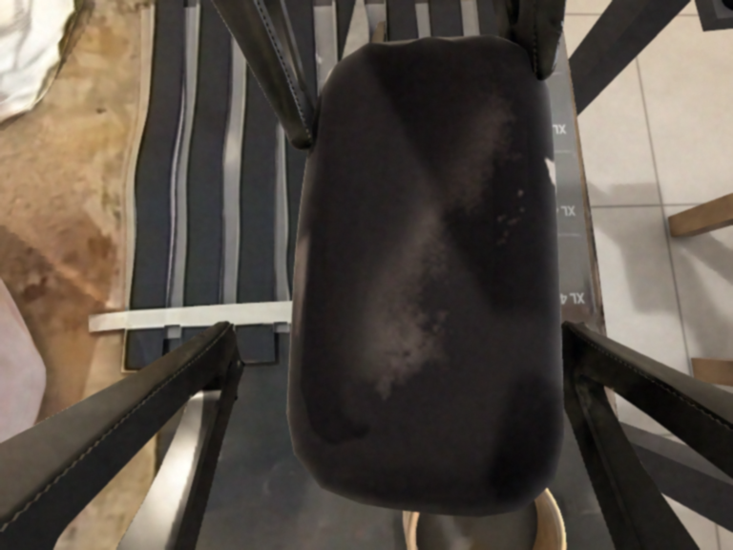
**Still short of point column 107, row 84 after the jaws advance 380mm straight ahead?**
Nope

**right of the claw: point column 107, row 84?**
Nope

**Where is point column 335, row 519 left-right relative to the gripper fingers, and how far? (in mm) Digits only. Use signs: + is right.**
-28

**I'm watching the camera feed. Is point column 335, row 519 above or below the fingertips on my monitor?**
Below

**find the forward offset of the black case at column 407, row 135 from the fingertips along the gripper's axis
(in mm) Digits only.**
11

